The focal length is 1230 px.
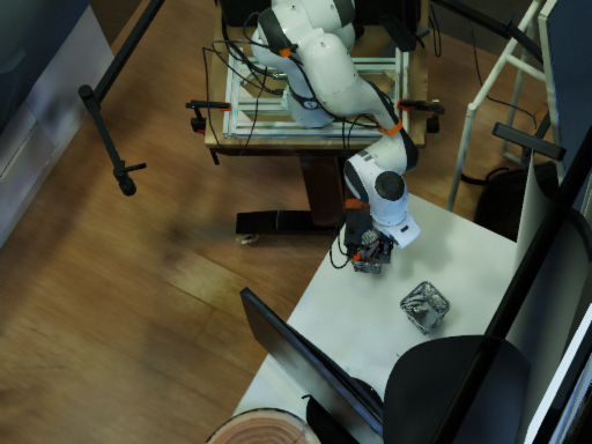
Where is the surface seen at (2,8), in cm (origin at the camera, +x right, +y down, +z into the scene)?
(-87.9, -64.0, 368.2)

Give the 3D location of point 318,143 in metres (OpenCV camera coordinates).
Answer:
(0.062, -0.213, 3.352)

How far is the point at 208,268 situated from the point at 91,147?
0.640m

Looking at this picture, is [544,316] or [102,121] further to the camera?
[102,121]

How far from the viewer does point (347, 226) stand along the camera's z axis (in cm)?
291.9

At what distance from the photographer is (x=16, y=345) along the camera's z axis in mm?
4047

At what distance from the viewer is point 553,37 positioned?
2.570 metres

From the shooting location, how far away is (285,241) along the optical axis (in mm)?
4094

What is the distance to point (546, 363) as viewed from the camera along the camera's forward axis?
5.863 ft

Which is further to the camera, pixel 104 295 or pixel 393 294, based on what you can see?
pixel 104 295

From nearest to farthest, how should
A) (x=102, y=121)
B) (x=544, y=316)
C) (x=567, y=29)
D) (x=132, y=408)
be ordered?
(x=544, y=316) → (x=567, y=29) → (x=102, y=121) → (x=132, y=408)

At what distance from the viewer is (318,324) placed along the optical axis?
125.62 inches

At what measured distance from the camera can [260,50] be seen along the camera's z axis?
2.993m

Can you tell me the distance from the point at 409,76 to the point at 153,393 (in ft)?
4.381

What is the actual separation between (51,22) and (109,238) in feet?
2.497

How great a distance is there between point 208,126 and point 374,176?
30.52 inches

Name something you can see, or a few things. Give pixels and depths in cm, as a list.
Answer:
- grey mesh organiser (375, 266): 323.5 cm

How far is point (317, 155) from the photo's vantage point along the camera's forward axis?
3.417 metres
